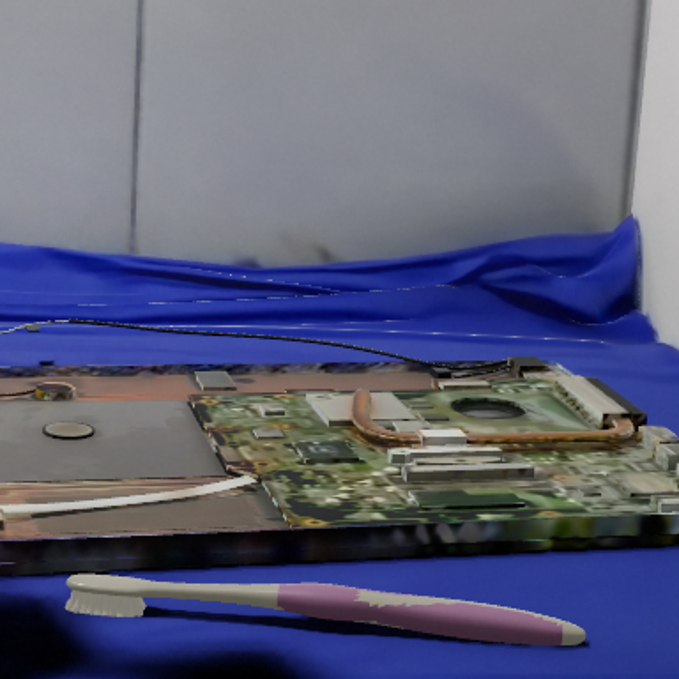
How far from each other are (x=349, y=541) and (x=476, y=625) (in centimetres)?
8.8

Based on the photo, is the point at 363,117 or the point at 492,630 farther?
the point at 363,117

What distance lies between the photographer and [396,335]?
3.708ft

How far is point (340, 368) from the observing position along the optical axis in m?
1.01

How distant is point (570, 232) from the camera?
1.21m

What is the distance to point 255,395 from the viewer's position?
37.35 inches

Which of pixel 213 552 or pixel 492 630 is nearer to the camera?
pixel 492 630

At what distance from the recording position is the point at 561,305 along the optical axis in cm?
118.0

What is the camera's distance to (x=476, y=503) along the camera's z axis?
2.646 feet

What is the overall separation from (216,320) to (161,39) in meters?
0.17

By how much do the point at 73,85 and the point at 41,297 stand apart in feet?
0.41

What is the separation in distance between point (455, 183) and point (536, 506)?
1.375 ft

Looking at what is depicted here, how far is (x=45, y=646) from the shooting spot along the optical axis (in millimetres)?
676

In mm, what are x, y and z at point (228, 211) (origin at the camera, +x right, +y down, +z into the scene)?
(-65, -76, 1185)

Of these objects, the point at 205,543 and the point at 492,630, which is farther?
the point at 205,543

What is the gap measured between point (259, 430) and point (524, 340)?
0.29m

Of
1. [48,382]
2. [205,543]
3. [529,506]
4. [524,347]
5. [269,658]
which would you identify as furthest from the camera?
[524,347]

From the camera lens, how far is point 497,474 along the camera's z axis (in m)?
0.84

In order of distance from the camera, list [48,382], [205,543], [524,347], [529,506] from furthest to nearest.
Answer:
[524,347] > [48,382] > [529,506] > [205,543]

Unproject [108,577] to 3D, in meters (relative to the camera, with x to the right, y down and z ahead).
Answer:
(-0.082, 0.085, 0.712)

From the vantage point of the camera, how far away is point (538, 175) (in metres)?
1.20

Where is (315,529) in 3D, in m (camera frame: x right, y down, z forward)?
(-0.009, 0.073, 0.767)

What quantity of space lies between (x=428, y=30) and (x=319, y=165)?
0.333 feet
